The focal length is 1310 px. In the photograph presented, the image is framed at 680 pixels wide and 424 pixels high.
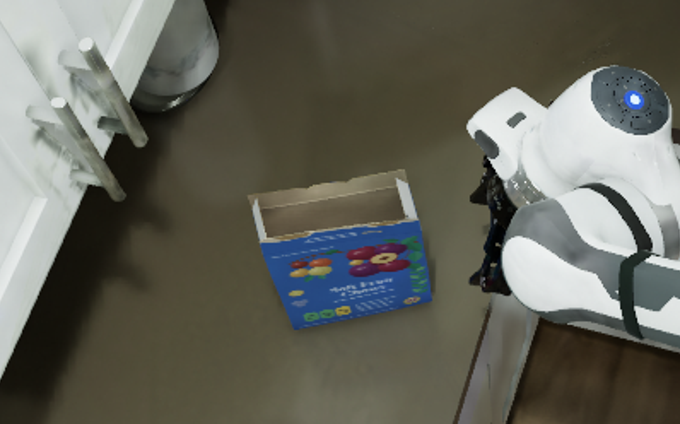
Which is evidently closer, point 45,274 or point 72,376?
point 45,274

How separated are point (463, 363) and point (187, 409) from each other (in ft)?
1.068

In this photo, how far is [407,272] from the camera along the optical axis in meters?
1.451

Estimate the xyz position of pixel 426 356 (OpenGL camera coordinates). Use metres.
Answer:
(0.100, -0.168, -1.516)

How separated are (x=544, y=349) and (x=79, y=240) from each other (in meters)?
1.101

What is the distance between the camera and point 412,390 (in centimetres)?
150.1

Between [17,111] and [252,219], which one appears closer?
[17,111]

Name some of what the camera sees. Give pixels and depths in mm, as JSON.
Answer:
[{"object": "blue box", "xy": [354, 272], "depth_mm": 1431}]

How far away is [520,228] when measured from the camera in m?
1.056

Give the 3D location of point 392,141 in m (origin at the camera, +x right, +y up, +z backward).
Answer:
(0.066, 0.089, -1.647)

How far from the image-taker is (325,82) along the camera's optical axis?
1697mm

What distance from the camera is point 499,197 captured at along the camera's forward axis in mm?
1227

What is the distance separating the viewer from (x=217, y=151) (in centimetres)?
167.3

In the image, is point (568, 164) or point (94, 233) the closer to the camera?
point (568, 164)

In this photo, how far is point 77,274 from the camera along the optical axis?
1622 millimetres

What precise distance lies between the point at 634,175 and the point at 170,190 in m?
0.744

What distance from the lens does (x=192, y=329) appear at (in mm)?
1570

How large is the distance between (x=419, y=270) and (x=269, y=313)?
0.704ft
